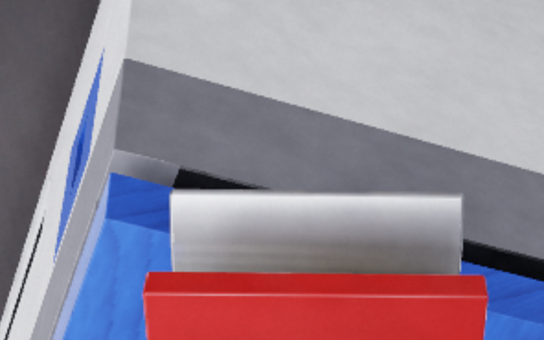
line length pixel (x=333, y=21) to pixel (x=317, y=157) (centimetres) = 4
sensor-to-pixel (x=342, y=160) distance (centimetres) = 19
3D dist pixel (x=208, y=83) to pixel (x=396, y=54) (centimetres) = 4
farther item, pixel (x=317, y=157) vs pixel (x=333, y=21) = pixel (x=333, y=21)
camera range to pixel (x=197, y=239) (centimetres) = 12
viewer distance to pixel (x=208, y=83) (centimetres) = 19
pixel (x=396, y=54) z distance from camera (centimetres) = 22
